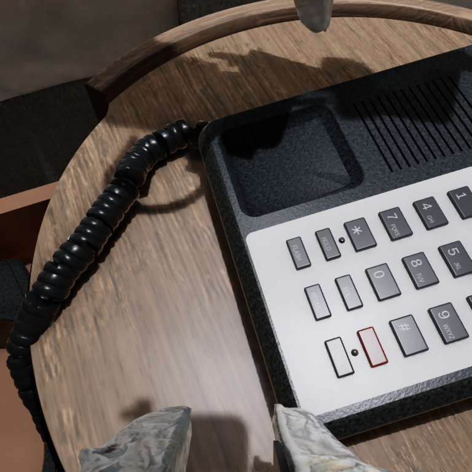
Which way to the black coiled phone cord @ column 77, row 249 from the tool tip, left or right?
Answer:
Left.
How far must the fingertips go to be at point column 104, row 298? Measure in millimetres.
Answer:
109 mm.
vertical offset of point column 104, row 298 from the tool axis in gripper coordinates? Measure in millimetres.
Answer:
17 mm up.
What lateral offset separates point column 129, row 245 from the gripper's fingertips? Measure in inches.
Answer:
2.1 in left.
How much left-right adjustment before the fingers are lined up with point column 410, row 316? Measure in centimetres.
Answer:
6.6 cm right.
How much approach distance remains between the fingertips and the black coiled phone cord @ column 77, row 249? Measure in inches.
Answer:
3.2 in.
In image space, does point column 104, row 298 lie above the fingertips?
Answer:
Yes.
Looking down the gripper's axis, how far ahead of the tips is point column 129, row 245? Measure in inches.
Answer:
4.0 in.
